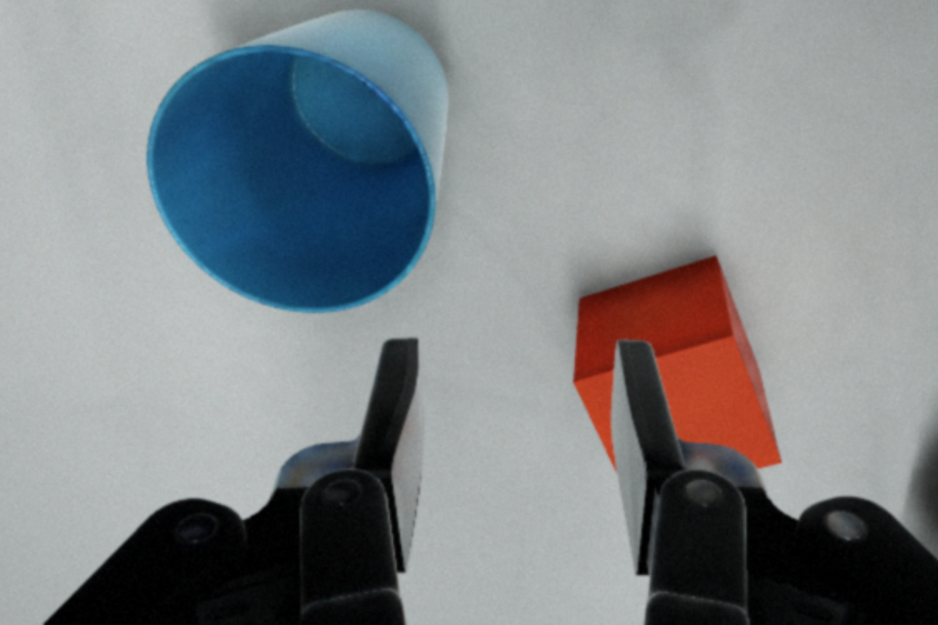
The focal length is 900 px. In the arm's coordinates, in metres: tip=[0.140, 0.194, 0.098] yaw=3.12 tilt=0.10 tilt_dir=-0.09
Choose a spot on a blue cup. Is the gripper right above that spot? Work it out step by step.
Blue cup: at (344, 202)
Where the gripper would land: (563, 107)
Offset right in the picture ~ -0.070 m
Offset up in the picture ~ -0.026 m
Picture right, in the arm's axes = (cos(yaw), sin(yaw)) = (cos(3.12), sin(3.12)) = (-1.000, 0.022)
Picture up, in the arm's axes = (-sin(yaw), cos(yaw)) = (-0.022, -1.000)
Move = offset right * picture right + offset up * picture up = -0.070 * (-1.000, 0.022) + (-0.026) * (-0.022, -1.000) = (0.071, 0.024) m
New position = tip + move = (0.140, 0.194) + (0.071, 0.024) = (0.211, 0.218) m
Distance to move = sqrt(0.071**2 + 0.024**2) = 0.075 m
Lined up (within 0.02 m)? 0.075 >= 0.02, so no
